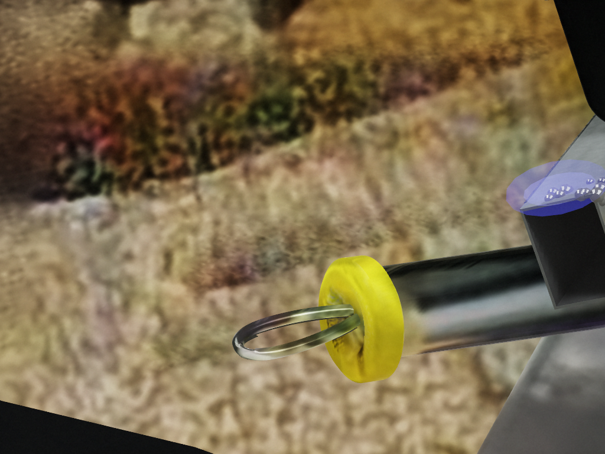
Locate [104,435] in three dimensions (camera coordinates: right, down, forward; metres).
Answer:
(-0.100, 0.105, 1.153)

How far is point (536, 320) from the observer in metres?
0.585

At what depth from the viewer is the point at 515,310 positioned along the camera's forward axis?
22.84 inches

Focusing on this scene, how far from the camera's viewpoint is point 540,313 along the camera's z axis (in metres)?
0.584

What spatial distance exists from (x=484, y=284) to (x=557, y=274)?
0.522 feet

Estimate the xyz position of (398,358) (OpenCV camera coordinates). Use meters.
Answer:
(0.024, 0.032, 0.565)

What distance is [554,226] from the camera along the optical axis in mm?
421

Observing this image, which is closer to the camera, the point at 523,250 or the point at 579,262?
the point at 579,262

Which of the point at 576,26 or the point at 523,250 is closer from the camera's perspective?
the point at 576,26

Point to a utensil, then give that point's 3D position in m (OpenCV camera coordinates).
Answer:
(452,301), at (0.037, 0.019, 0.572)

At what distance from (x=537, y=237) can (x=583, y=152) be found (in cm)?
2.5

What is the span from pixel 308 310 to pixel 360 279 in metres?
0.016

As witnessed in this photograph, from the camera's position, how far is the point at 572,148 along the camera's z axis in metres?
0.435

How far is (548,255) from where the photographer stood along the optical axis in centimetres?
41.6

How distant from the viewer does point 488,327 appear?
579 millimetres

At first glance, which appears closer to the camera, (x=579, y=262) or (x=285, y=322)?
(x=579, y=262)

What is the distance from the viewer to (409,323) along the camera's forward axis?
56.7 cm

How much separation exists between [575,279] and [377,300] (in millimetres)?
140
